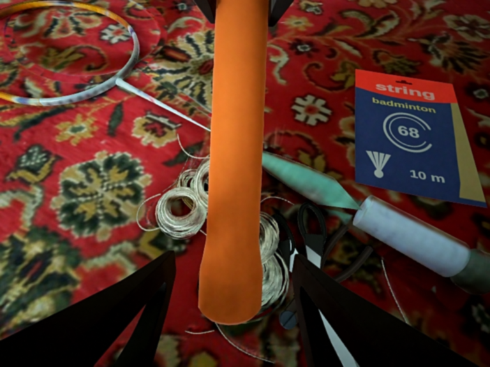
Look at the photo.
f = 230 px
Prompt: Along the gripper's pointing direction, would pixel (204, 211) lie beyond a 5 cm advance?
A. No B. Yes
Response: B

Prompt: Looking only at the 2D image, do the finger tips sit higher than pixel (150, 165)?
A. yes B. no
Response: B

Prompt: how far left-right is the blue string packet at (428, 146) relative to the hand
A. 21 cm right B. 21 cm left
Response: A

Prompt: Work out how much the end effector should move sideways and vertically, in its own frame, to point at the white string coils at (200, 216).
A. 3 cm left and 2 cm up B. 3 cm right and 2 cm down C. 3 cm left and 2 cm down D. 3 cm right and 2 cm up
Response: C

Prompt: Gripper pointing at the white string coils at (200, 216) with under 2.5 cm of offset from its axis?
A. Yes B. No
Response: B

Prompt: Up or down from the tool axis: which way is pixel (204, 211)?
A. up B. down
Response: B

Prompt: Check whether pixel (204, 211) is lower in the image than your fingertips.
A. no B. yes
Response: A

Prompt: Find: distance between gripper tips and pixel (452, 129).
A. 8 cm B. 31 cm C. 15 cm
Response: B

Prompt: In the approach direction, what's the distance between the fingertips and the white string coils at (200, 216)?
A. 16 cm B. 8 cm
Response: B

